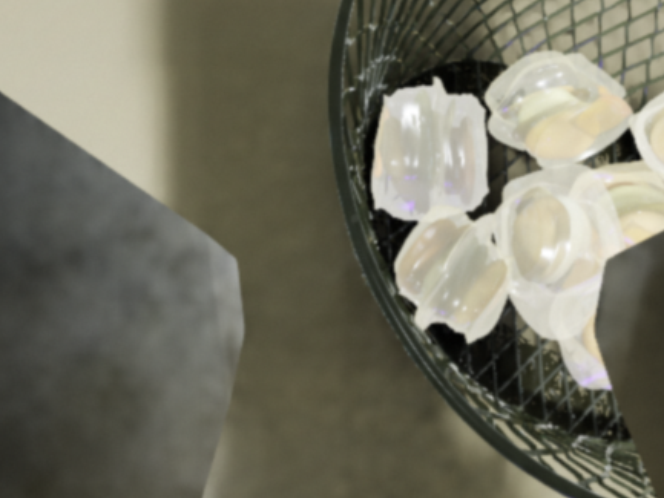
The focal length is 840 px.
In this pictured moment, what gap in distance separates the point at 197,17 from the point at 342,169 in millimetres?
138

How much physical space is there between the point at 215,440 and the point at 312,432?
0.547ft

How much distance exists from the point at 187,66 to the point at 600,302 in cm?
19.7

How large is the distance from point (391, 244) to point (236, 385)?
6.6cm

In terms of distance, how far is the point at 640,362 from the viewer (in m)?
0.089

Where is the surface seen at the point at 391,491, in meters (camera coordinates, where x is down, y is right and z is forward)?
(0.074, 0.018, 0.258)

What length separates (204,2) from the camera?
27.9 cm

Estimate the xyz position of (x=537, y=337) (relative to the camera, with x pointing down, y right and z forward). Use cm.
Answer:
(2.9, 6.8, 27.4)

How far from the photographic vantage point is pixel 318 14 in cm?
28.7

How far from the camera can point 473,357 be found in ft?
0.882

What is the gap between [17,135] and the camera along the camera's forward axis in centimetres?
4.6

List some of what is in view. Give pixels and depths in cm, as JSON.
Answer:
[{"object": "black wire mesh basket", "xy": [517, 370], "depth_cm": 27.0}]

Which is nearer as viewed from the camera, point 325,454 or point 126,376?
point 126,376

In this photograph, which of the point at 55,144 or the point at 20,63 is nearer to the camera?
the point at 55,144

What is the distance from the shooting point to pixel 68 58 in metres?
0.265

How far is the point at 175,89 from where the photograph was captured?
27.0cm

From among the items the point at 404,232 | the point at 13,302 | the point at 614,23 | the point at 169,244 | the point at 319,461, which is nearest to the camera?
the point at 13,302

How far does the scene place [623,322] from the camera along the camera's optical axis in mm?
95
